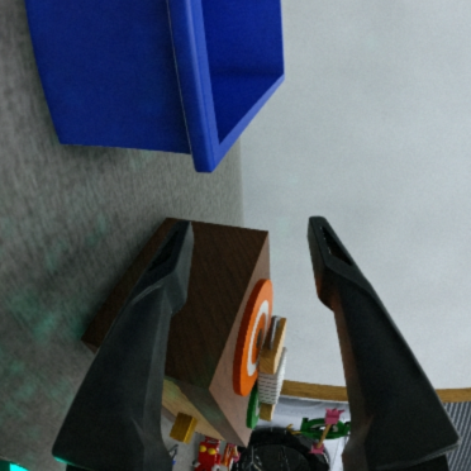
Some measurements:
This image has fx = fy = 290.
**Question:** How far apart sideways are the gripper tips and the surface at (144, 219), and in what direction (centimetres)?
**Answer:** Just about 5.8 centimetres to the left.

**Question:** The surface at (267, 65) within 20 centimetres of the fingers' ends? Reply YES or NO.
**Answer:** YES

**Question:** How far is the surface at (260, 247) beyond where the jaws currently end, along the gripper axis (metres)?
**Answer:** About 0.027 metres.

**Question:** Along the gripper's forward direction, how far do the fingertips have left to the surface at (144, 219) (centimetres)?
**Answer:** 4.4 centimetres from the fingertips.

